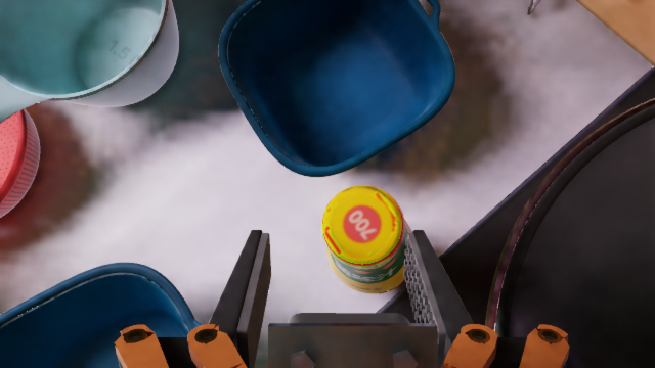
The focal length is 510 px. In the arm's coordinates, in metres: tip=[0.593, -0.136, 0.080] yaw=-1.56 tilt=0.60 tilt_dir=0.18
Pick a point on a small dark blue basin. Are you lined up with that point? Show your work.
Small dark blue basin: at (379, 57)
Spot straight below the gripper: (340, 251)
Gap right in the image ≈ 0.017 m
Gap up in the image ≈ 0.211 m
Image right, in the arm's axes = (cos(yaw), sin(yaw)) = (cos(-1.56), sin(-1.56)) = (0.011, -1.000)
Image up, in the arm's axes = (-sin(yaw), cos(yaw)) = (1.000, 0.011)
Move = gap right * image right + gap up * image up = 0.017 * (0.011, -1.000) + 0.211 * (1.000, 0.011) = (0.211, -0.015) m
Target = tip + move = (0.593, -0.136) + (0.211, -0.015) = (0.804, -0.151) m
Length of the move = sqrt(0.211^2 + (-0.015)^2) = 0.212 m
Lined up (within 0.02 m)? 0.212 >= 0.02, so no
